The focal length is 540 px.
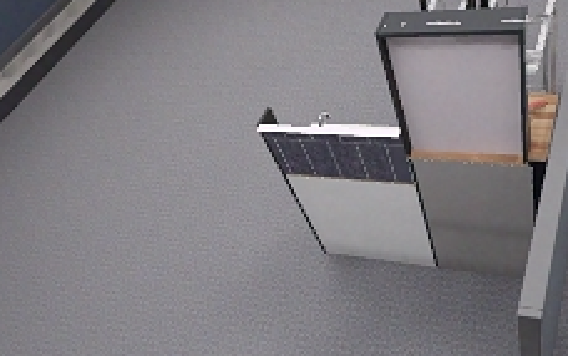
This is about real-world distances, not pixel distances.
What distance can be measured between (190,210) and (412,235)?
4.030ft

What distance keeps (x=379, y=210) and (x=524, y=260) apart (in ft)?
1.73

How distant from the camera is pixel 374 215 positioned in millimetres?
1890

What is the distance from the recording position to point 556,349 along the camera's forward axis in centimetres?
159.0

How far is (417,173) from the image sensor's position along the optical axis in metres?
1.63

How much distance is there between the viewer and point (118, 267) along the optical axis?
8.621 feet

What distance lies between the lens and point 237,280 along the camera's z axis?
230.7 cm

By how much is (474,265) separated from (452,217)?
0.903 ft

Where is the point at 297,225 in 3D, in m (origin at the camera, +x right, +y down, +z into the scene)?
(0.069, 0.217, 2.400)

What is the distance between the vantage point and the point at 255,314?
2.15 m

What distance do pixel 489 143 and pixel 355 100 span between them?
1.45 meters

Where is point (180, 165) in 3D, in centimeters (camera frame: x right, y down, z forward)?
(-52.0, -4.5, 299.9)

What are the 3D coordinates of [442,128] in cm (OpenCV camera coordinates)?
(44.6, -13.6, 149.3)

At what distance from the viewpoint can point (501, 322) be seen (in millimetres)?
1728

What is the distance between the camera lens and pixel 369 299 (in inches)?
78.49

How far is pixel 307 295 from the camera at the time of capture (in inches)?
83.42
